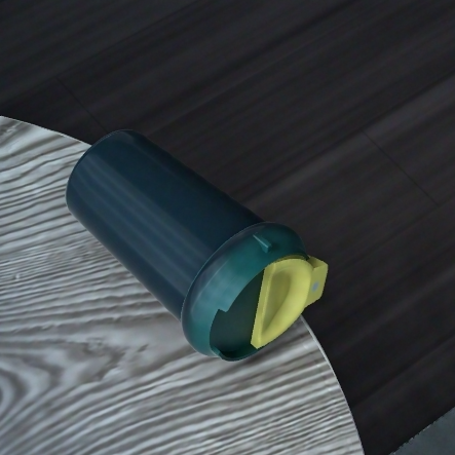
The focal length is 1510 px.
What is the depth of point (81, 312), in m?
0.884
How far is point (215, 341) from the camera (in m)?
0.836
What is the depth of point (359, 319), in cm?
215.9
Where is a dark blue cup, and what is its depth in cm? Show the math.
Location: (259, 282)
Opposite edges: (99, 139), (284, 331)
Span in pixels = √((284 - 99)² + (331 - 139)²) = 267 px
Actual span ≈ 15.3 cm
Depth = focal length · actual span / span in pixels = 1510 · 15.3 / 267 = 86.5 cm
